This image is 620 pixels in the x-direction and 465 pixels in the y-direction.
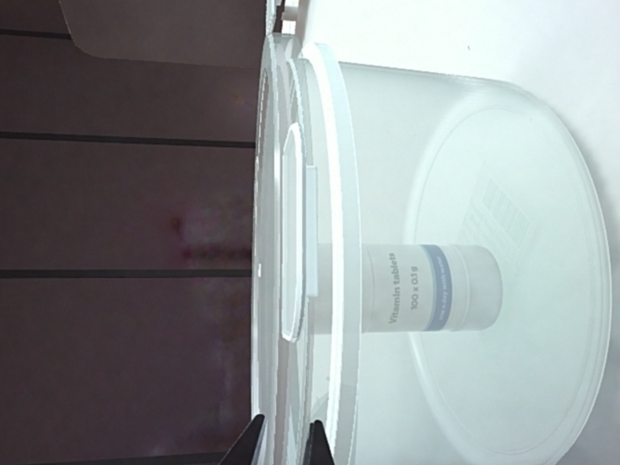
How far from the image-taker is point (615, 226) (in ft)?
0.385

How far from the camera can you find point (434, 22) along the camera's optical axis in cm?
22.5

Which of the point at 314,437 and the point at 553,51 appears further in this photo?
the point at 553,51

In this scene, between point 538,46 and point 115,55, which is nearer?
point 538,46

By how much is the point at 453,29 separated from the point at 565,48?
0.260 ft

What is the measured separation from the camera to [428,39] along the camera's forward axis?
9.11 inches

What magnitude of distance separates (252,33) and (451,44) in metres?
0.615

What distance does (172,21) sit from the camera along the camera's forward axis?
0.724 metres

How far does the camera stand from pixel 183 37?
2.460ft

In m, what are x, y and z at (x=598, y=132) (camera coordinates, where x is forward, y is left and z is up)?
(0.123, -0.076, 0.026)

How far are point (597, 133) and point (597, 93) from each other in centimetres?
1.1

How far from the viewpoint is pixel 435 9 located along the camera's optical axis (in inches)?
8.82

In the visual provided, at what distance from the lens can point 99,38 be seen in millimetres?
741

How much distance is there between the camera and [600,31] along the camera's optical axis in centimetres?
12.2

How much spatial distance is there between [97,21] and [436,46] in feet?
2.192

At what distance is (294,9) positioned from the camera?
72.4 cm

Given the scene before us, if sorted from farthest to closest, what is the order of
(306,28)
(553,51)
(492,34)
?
(306,28)
(492,34)
(553,51)

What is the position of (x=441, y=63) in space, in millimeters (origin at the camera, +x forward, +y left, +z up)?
(217, -61, 79)

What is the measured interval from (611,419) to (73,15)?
2.678 ft

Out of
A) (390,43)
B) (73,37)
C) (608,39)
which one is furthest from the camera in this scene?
(73,37)

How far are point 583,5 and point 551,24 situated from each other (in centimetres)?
1.3

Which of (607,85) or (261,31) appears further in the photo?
(261,31)

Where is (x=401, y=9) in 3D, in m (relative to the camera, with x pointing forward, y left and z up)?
(0.269, -0.053, 0.129)
